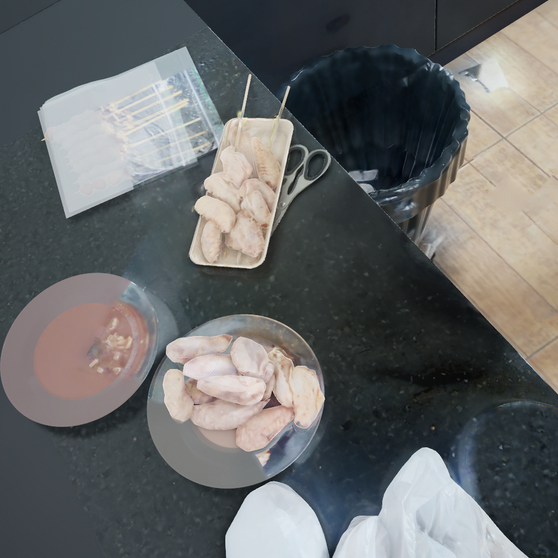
the raw chicken wings near (220,212)/the wing near (308,405) farther from lens: The raw chicken wings
the round plate near (236,466) depth value: 869 millimetres
farthest of point (347,544) and point (221,418): Point (221,418)
camera-nearest of point (229,360) and point (19,89): Point (229,360)
measured depth of point (45,59): 1349 millimetres
point (380,58) range from camera: 1803 millimetres
point (390,47) camera distance: 1787 millimetres
